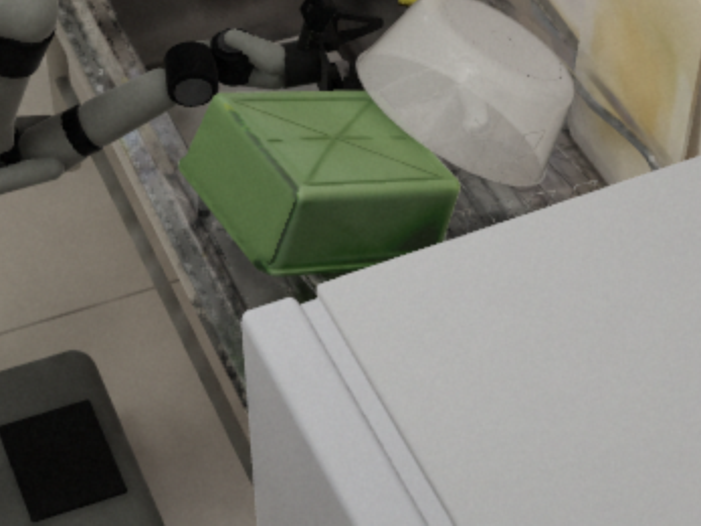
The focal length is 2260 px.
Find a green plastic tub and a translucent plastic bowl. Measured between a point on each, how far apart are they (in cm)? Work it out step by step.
Green plastic tub: pixel (249, 166), depth: about 253.5 cm
Translucent plastic bowl: pixel (453, 63), depth: about 263.9 cm
Gap across the image: about 26.1 cm
Depth gap = 263.9 - 253.5 = 10.4 cm
Total distance = sqrt(gap across the image^2 + depth gap^2) = sqrt(26.1^2 + 10.4^2) = 28.1 cm
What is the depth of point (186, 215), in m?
2.823
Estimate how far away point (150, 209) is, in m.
2.851
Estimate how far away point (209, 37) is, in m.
3.497
